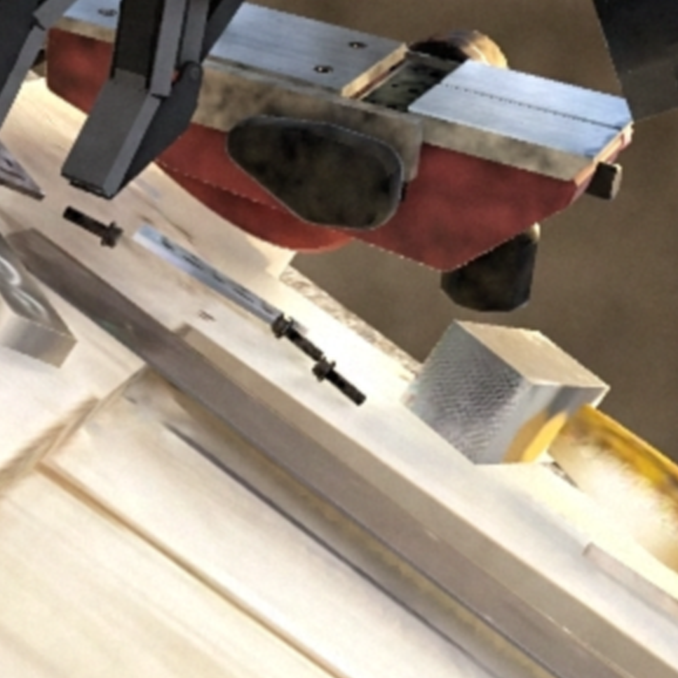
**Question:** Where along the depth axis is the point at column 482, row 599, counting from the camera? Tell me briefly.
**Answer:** 79.8 centimeters, roughly.

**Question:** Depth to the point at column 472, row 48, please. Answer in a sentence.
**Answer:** That's 104.2 centimeters.

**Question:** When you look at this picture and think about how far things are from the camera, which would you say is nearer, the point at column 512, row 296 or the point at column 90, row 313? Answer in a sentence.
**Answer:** The closer one is the point at column 90, row 313.

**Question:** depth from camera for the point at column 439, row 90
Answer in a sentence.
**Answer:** I'd say 99.1 centimeters.

